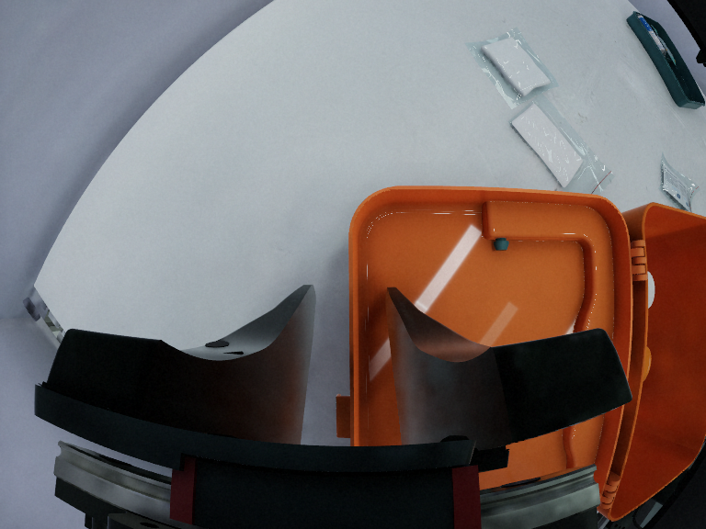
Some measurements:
Input: Question for the scene: gripper goes 12 cm ahead in its facing direction — is the white gauze packet at (515,68) still beyond it? (yes/no)
Output: Yes
Input: Still short of the point at (619,142) after the jaws advance 31 cm straight ahead? (yes/no)
Output: No
Input: Could you estimate how far the white gauze at (552,151) is from the fingertips of the gripper?
Output: Something like 26.1 cm.
Input: What lateral offset separates the white gauze packet at (515,68) from the gripper's fingertips?
Output: Probably 17.3 cm right.
Input: From the wrist camera, does the point at (208,213) show up left or right of the gripper?
Output: Left, no doubt.
Input: How far do I need to slide sideways to line up with the point at (483,236)?
Output: 7.2 cm right or so.
Input: How far laterally do the gripper fingers have to travel to be aligned with the point at (619,142)?
Output: Estimate: 33.7 cm right.
Input: What forward advance puts the fingertips level with the point at (208,213)?
Output: Approximately 9.1 cm.
